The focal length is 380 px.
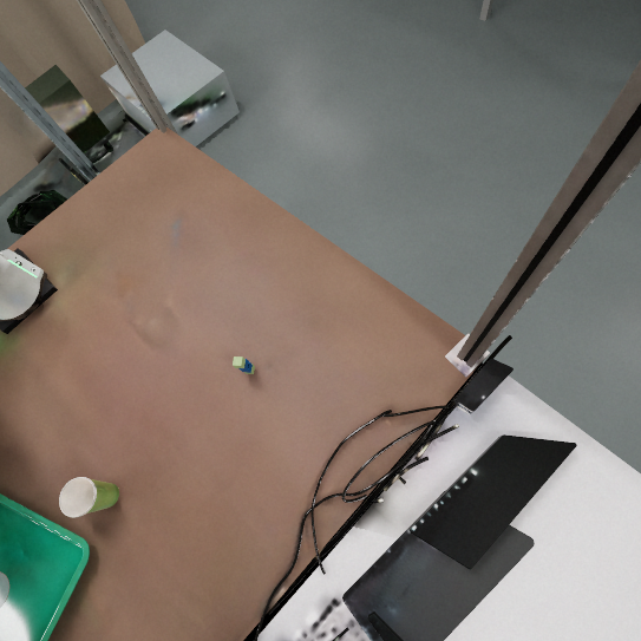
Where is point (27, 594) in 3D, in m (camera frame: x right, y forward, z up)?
(-0.591, 0.745, -0.556)

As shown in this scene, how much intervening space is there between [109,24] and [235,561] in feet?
4.11

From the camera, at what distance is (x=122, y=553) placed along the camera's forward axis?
0.75m

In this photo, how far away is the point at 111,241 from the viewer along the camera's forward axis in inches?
42.77

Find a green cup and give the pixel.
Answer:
(78, 489)

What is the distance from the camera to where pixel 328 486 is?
74.7 cm

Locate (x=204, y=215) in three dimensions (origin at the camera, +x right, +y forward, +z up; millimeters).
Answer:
(-316, 1075, 284)

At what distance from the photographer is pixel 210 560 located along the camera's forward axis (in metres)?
0.72

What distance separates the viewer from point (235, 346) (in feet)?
2.96

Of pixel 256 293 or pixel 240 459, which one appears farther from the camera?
pixel 256 293

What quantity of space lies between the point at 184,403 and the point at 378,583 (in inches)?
21.54

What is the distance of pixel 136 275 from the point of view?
1.03m

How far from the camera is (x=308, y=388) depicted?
0.83 meters

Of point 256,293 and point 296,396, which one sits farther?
point 256,293

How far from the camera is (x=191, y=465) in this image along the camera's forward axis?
804 mm

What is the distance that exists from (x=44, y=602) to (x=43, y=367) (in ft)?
1.69

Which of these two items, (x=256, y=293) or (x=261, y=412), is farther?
(x=256, y=293)

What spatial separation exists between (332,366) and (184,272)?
0.47 metres
